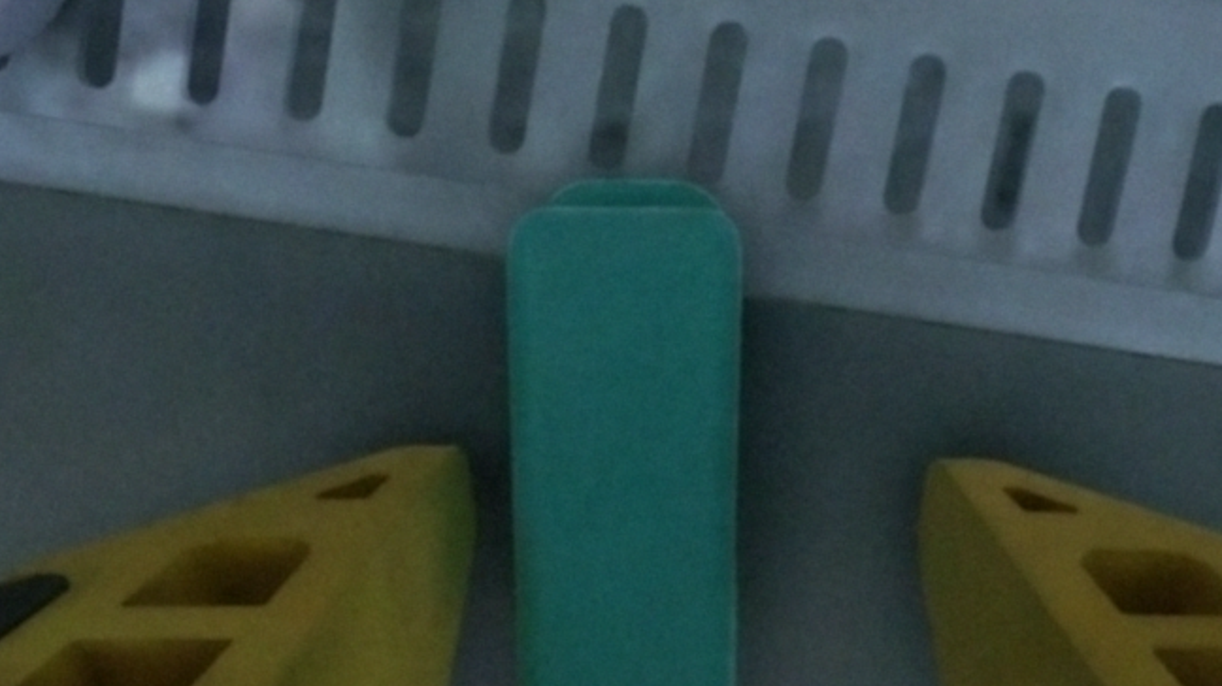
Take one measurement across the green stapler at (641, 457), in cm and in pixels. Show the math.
Actual size ≈ 1.9 cm
Edge pixels: (512, 457), (737, 457)
Size in the image = 737 - 512 = 225 px
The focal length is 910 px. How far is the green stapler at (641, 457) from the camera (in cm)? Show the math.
Distance from the camera = focal length * actual size / size in the image = 910 * 1.9 / 225 = 7.7 cm
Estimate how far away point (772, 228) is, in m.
0.099
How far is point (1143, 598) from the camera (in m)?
0.076
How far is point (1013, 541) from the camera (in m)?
0.074
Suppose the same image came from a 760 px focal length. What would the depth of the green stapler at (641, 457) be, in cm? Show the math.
Distance from the camera = focal length * actual size / size in the image = 760 * 1.9 / 225 = 6.4 cm
